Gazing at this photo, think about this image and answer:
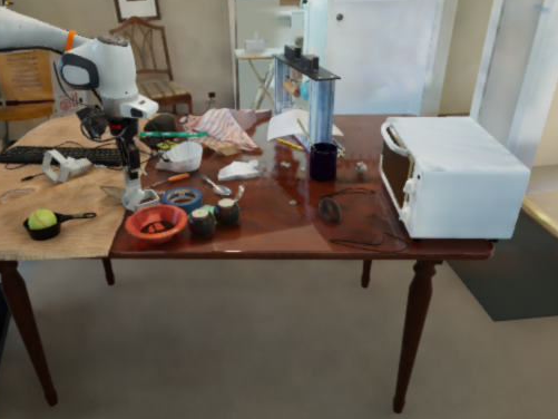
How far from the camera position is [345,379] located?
1.728 m

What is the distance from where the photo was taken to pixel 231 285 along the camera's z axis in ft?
7.130

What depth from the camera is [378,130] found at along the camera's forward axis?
1.766 metres

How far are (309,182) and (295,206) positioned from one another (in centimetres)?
15.6

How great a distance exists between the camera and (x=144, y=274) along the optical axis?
2236 mm

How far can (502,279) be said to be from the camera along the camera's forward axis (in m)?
2.233

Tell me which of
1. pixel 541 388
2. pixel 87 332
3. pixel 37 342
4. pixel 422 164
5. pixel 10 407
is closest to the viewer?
pixel 422 164

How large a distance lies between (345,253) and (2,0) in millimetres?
1586

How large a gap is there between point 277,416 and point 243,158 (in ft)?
2.916

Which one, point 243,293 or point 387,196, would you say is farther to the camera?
point 243,293

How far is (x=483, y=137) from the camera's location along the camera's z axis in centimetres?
116.8

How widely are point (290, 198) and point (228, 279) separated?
40.45 inches

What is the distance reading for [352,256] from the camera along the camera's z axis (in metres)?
1.083

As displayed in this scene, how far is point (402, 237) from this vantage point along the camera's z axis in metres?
1.132

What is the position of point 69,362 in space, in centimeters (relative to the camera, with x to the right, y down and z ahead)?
(-81.9, 59.8, 176.5)

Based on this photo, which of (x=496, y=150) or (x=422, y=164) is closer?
(x=422, y=164)

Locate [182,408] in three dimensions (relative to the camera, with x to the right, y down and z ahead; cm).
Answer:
(-34.0, 69.5, 160.7)
